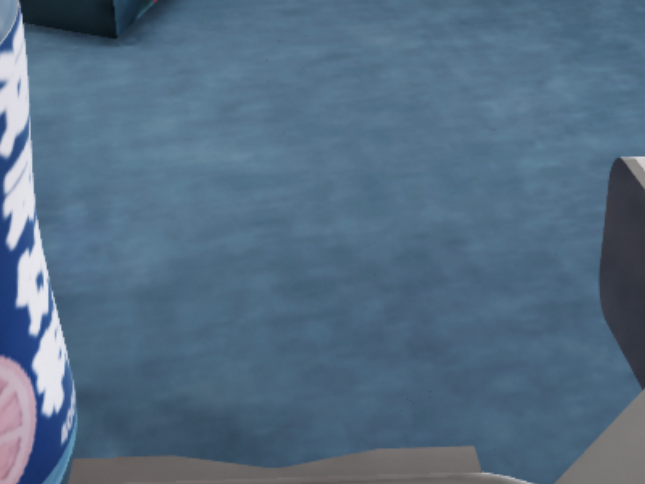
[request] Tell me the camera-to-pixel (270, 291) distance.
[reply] roughly 321 millimeters
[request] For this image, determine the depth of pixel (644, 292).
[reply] roughly 139 millimeters
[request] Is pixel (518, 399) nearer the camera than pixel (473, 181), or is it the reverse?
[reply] pixel (518, 399)
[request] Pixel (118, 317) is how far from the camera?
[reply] roughly 313 millimeters
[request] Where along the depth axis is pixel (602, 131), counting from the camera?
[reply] roughly 383 millimeters
